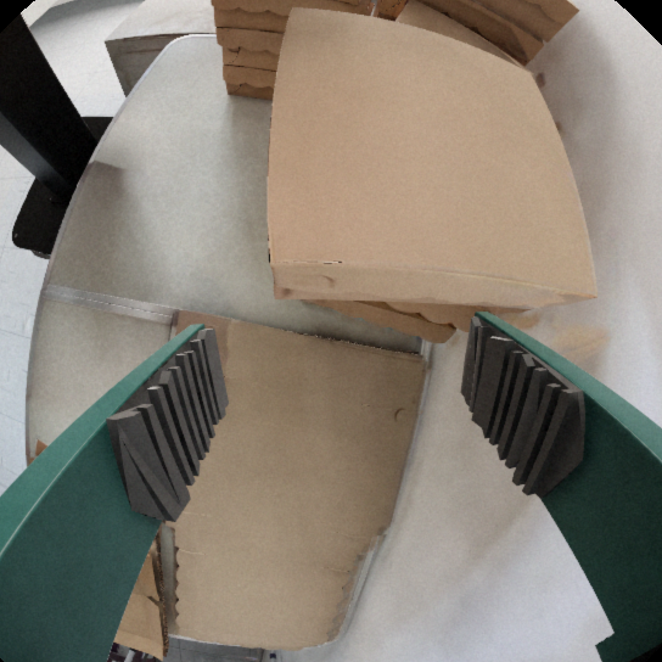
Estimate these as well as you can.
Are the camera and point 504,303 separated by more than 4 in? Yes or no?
Yes.
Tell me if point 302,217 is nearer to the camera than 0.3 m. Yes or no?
Yes.
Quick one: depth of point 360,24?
13.7 cm.
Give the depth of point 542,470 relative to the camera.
4.2 cm.
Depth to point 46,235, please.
56.9 cm.
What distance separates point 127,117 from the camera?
37.4 cm.
